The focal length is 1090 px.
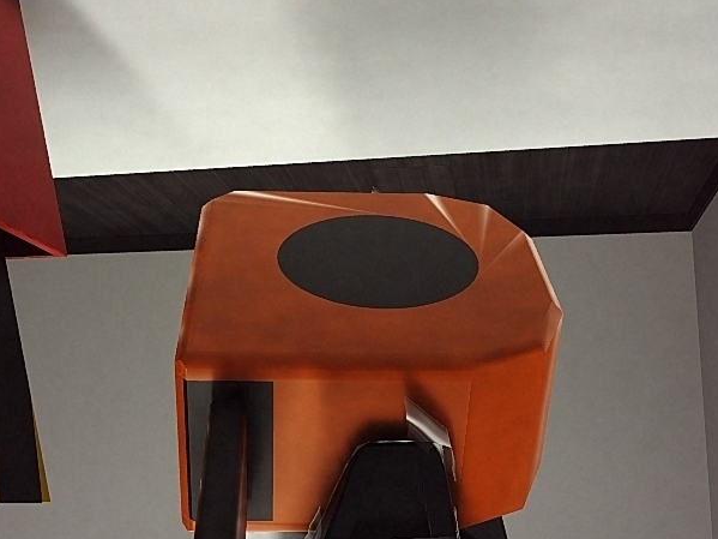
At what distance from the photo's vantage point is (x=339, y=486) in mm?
124

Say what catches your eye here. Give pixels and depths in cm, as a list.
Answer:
- tape measure (341, 358): 12.0 cm

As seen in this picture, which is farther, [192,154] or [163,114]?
[192,154]

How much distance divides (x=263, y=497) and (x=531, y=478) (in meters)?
0.04

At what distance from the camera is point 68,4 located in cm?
29.0

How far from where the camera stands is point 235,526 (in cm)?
10.2

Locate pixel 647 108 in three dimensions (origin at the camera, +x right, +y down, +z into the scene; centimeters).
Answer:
(9.8, -5.4, 37.1)

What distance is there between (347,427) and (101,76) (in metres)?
0.24

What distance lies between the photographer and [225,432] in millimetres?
114

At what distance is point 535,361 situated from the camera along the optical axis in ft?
0.41

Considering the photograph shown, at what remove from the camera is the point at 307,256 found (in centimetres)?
14.0

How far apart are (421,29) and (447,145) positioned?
0.340ft

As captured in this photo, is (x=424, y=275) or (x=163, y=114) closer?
(x=424, y=275)

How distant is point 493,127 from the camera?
1.275ft

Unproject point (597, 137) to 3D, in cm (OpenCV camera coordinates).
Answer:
(8.7, -4.8, 40.0)

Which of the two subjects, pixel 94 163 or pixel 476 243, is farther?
pixel 94 163

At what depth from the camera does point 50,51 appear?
320 mm

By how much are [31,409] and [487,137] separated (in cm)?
20.1
